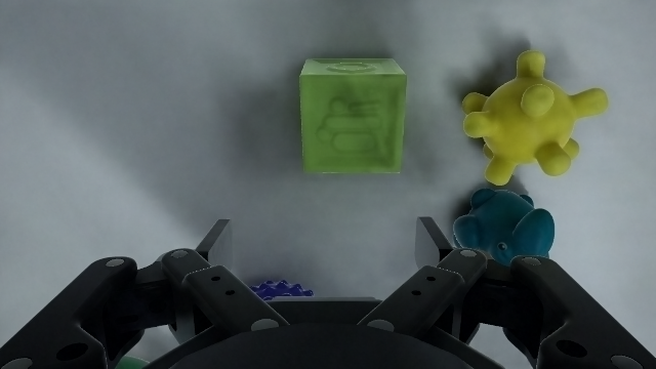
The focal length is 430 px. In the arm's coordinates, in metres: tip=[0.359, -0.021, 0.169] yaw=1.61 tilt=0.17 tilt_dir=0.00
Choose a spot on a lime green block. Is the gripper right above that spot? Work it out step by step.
Lime green block: at (345, 131)
Going straight down, the gripper lands at: (327, 150)
Gap right in the picture ≈ 0.010 m
Gap up in the picture ≈ 0.031 m
Picture right, in the arm's axes = (cos(yaw), sin(yaw)) = (cos(1.61), sin(1.61)) = (-0.039, 0.999)
Picture up, in the arm's axes = (-sin(yaw), cos(yaw)) = (-0.999, -0.039)
Move = gap right * picture right + gap up * picture up = 0.010 * (-0.039, 0.999) + 0.031 * (-0.999, -0.039) = (-0.031, 0.009) m
Target = tip + move = (0.359, -0.021) + (-0.031, 0.009) = (0.328, -0.012) m
Distance to move = sqrt((-0.031)^2 + 0.009^2) = 0.032 m
Lined up (within 0.02 m)? 0.032 >= 0.02, so no
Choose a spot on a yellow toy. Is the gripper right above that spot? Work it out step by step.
Yellow toy: at (511, 132)
Going straight down, the gripper lands at: (327, 150)
Gap right in the picture ≈ 0.101 m
Gap up in the picture ≈ 0.028 m
Picture right, in the arm's axes = (cos(yaw), sin(yaw)) = (cos(1.61), sin(1.61)) = (-0.039, 0.999)
Picture up, in the arm's axes = (-sin(yaw), cos(yaw)) = (-0.999, -0.039)
Move = gap right * picture right + gap up * picture up = 0.101 * (-0.039, 0.999) + 0.028 * (-0.999, -0.039) = (-0.032, 0.100) m
Target = tip + move = (0.359, -0.021) + (-0.032, 0.100) = (0.327, 0.079) m
Distance to move = sqrt((-0.032)^2 + 0.100^2) = 0.105 m
Lined up (within 0.02 m)? 0.105 >= 0.02, so no
